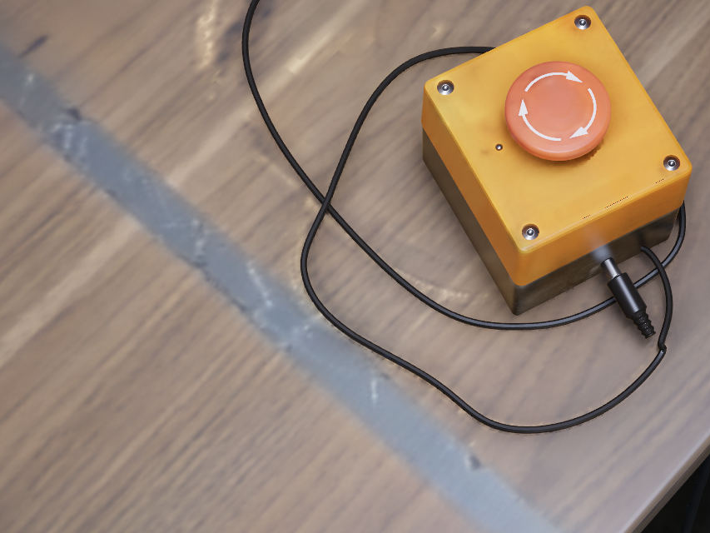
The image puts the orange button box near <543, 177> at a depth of 81.3 cm.
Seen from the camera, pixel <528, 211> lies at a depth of 80.8 cm.
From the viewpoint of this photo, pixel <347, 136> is 89.2 cm away.
